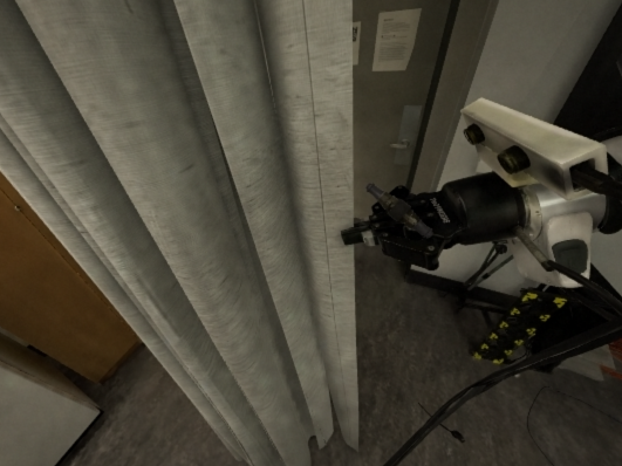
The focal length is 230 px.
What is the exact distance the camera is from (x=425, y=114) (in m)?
1.45

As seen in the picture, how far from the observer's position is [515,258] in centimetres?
28.9

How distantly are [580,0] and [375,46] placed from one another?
2.668 feet

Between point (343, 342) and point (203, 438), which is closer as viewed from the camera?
point (343, 342)

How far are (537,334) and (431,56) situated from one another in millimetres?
1630

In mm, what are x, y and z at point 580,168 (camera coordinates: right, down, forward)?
(172, -44, 161)

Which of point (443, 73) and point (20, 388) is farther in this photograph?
point (443, 73)

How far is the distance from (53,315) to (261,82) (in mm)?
1512

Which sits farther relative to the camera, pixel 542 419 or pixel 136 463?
pixel 542 419

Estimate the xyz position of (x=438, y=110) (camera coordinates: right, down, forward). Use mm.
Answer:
(756, -760, 1411)

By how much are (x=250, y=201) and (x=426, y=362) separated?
5.442 ft

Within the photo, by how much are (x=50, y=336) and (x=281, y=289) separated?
56.30 inches

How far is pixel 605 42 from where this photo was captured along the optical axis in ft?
2.58

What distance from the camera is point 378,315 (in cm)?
172.0

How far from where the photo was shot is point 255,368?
432 millimetres

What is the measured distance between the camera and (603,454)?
1240mm

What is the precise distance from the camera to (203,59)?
15.6cm

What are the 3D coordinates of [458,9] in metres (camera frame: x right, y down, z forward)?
(0.710, -1.106, 1.105)

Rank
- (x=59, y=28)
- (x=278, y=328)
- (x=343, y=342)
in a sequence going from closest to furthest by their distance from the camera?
1. (x=59, y=28)
2. (x=343, y=342)
3. (x=278, y=328)

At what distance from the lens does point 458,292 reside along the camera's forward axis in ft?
5.45

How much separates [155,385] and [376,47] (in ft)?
7.94

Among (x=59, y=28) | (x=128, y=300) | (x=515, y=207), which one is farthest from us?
(x=128, y=300)

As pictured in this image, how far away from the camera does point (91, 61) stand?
0.440ft
